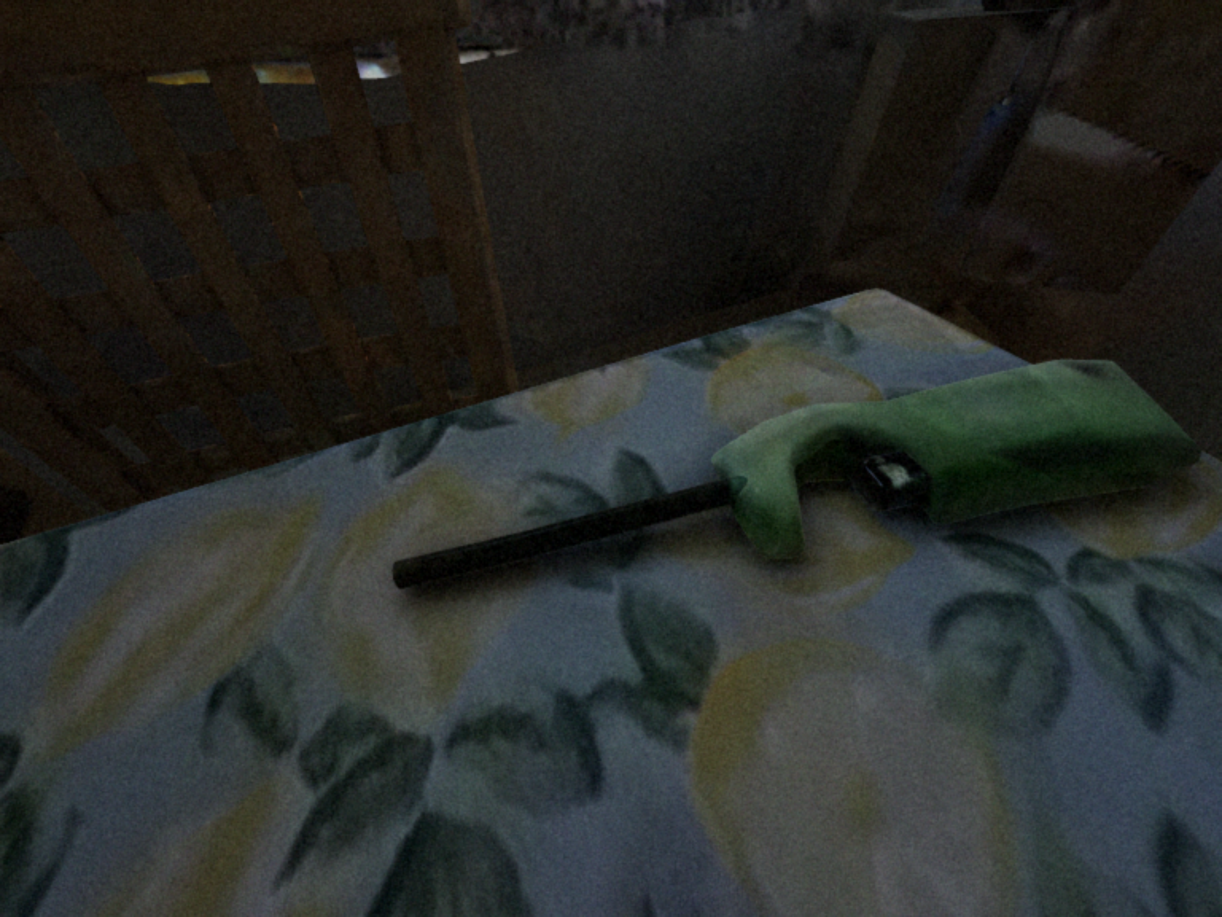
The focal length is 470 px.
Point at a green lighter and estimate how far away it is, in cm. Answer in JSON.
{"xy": [1057, 440], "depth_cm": 16.8}
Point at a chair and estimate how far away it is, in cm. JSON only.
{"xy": [247, 29], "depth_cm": 26.7}
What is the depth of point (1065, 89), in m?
0.620
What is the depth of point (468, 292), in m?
0.347
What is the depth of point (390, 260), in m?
0.335
